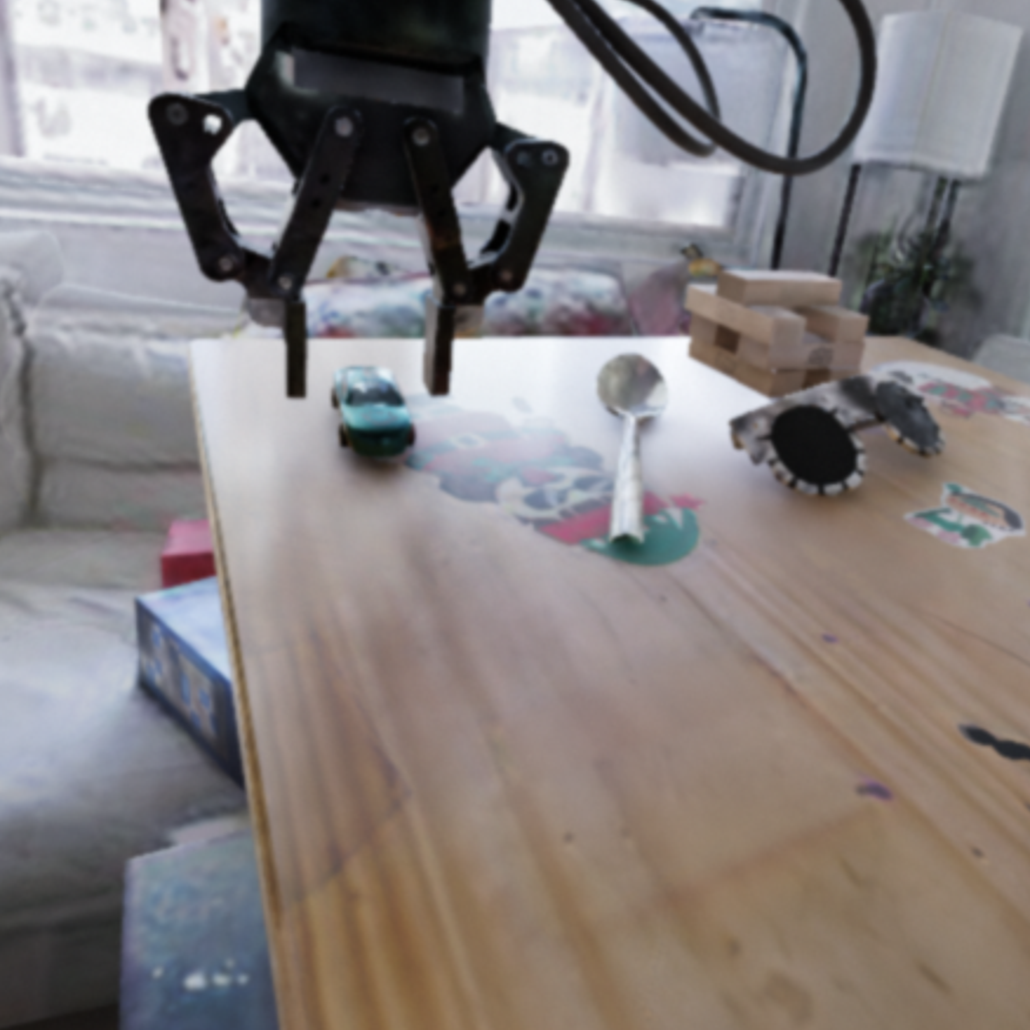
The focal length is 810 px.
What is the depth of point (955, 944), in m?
0.146
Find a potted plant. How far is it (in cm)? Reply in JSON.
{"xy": [883, 318], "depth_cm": 198.9}
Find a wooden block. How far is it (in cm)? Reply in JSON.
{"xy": [709, 353], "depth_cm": 48.0}
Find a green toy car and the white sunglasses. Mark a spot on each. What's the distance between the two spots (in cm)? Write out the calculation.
Green toy car: pixel (375, 400), depth ≈ 31.6 cm
White sunglasses: pixel (800, 447), depth ≈ 33.5 cm
Offset across the image ≈ 17.1 cm
Depth offset = 33.5 - 31.6 = 1.9 cm
Total distance = √(offset across the image² + depth offset²) = √(17.1² + 1.9²) = 17.2 cm
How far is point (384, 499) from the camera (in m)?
0.274
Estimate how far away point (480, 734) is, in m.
0.179
